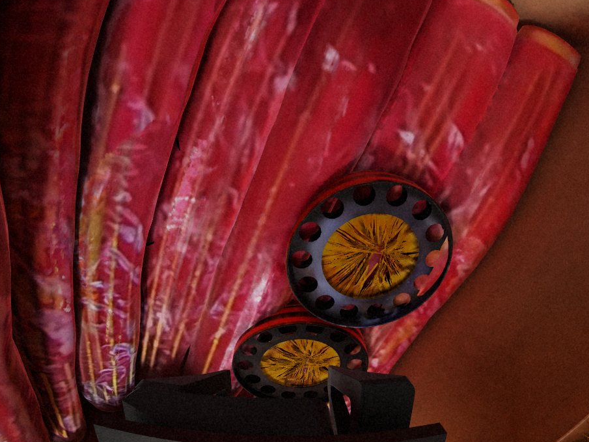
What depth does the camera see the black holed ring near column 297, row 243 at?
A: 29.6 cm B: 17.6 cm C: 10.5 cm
A
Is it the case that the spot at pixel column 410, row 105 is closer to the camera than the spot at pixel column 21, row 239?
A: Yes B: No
B
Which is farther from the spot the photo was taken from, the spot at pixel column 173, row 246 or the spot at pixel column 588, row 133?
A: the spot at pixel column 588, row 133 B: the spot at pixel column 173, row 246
B
